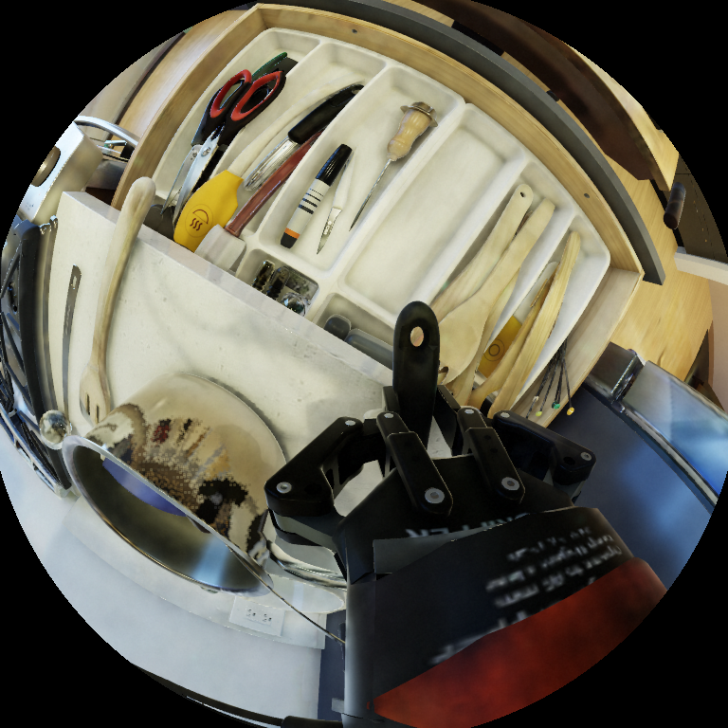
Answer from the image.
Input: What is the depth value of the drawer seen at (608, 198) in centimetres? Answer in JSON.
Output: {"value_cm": 16.2}
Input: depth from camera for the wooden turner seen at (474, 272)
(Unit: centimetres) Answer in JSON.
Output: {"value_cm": 26.1}
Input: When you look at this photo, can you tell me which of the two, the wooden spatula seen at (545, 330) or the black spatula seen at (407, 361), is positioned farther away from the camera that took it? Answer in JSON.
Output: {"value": "wooden spatula"}
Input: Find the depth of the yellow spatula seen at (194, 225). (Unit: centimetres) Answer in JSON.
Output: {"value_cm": 21.4}
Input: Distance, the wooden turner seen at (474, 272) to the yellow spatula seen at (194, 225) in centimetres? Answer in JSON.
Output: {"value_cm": 31.4}
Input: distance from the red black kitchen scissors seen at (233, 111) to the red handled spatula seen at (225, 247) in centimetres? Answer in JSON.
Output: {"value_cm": 16.7}
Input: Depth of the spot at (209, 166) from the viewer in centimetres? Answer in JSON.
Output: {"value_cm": 21.7}
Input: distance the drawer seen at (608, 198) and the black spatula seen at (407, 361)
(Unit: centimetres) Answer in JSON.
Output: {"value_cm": 32.2}
